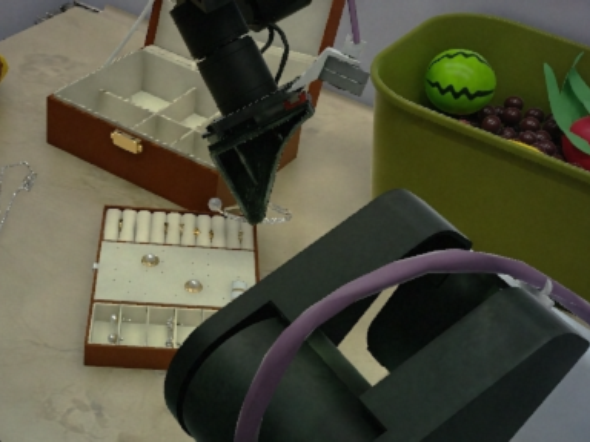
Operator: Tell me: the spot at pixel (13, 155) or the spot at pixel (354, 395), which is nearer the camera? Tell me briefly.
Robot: That would be the spot at pixel (354, 395).
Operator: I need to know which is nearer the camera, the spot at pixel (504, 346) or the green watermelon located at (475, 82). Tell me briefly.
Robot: The spot at pixel (504, 346) is nearer.
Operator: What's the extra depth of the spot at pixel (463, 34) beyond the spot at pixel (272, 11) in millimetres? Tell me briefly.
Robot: I'd say 270 mm.
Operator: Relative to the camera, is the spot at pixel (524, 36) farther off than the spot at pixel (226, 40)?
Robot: Yes
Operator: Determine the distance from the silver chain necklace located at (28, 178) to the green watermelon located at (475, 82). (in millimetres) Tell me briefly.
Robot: approx 488 mm
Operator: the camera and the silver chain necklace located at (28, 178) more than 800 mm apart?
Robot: Yes
